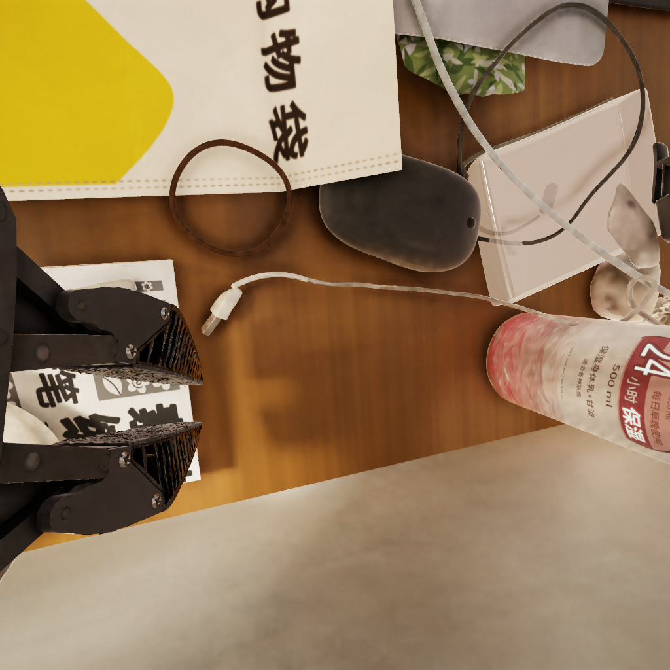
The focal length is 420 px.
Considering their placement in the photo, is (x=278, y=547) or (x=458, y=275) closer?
(x=278, y=547)

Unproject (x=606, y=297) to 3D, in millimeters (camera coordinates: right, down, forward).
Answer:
(202, -28, 310)

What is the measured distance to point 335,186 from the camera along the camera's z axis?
229 mm

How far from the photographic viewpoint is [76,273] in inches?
7.68

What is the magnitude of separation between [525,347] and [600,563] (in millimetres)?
120

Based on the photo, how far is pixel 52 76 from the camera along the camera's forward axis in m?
0.201

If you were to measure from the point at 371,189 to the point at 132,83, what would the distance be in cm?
13.3

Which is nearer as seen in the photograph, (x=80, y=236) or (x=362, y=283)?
(x=80, y=236)

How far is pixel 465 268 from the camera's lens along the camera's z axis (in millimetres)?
287

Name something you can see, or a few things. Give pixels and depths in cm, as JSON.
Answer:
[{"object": "dark grey mouse", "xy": [437, 209], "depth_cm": 23.7}, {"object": "brown elastic band", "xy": [186, 231], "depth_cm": 22.5}, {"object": "white usb cable", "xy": [226, 297], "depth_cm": 22.8}]

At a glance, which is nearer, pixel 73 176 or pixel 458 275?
pixel 73 176

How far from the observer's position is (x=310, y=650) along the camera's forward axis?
15.9 centimetres

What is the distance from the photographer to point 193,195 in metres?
0.229

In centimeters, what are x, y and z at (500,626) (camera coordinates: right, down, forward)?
(6.5, 11.4, 16.3)

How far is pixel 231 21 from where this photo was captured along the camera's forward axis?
0.221m

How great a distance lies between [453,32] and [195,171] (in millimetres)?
159

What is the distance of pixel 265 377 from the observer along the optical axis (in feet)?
0.837

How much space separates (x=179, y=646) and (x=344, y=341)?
0.171m
